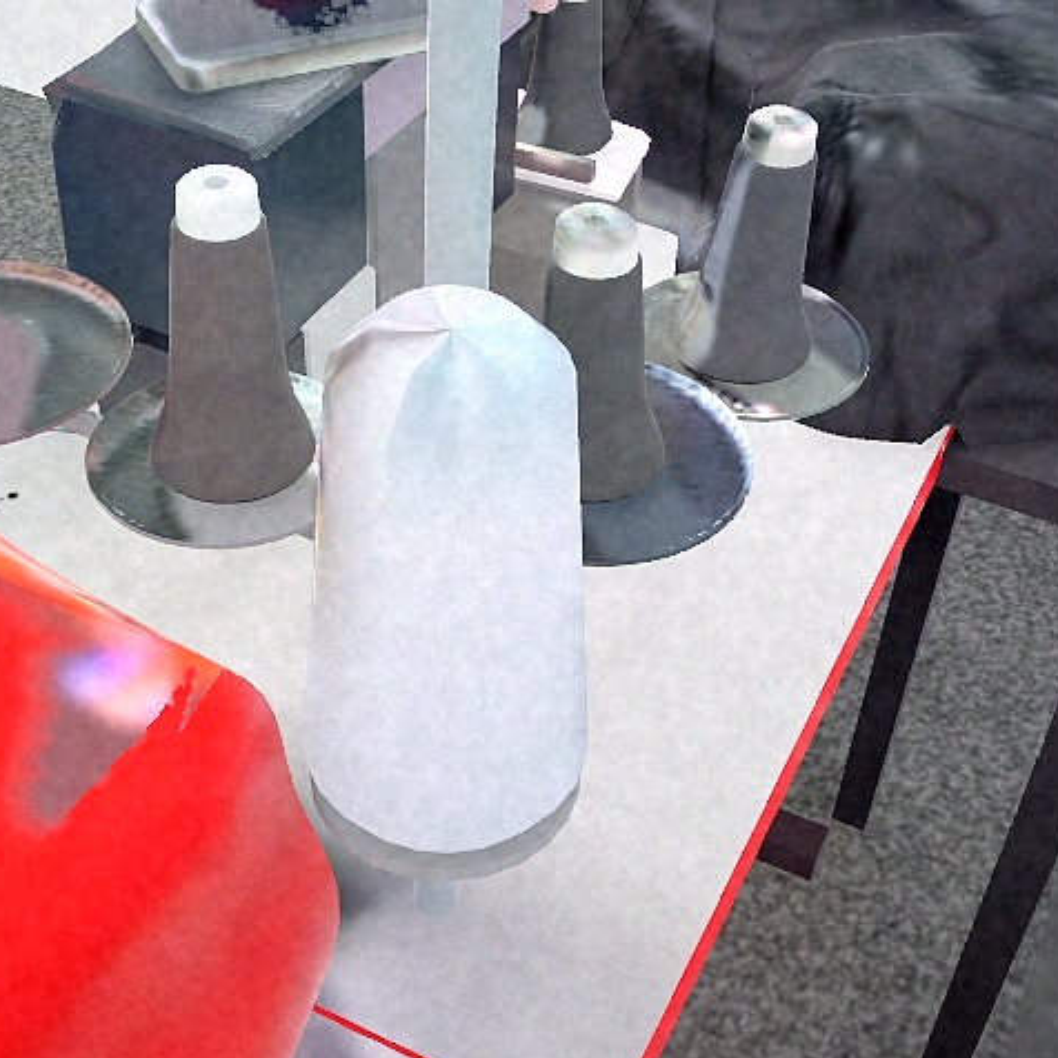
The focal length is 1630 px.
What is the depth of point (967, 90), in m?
0.94
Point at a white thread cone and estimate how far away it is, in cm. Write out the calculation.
Location: (452, 714)
Opposite edges: (313, 569), (581, 569)
Size in the image = 581 - 313 = 268 px
Physical size: about 7.6 cm
Distance from the camera = focal length * physical size / size in the image = 1630 * 7.6 / 268 = 46.2 cm
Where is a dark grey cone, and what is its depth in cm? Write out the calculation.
Location: (223, 258)
Opposite edges: (227, 504), (257, 197)
Size in the image = sqrt((257 - 227)^2 + (504 - 197)^2) = 308 px
Physical size: about 11.2 cm
Distance from the camera = focal length * physical size / size in the image = 1630 * 11.2 / 308 = 59.3 cm
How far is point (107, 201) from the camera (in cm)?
77.8
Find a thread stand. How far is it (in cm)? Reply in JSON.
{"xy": [1, 341], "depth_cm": 67.0}
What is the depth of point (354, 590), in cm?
44.4
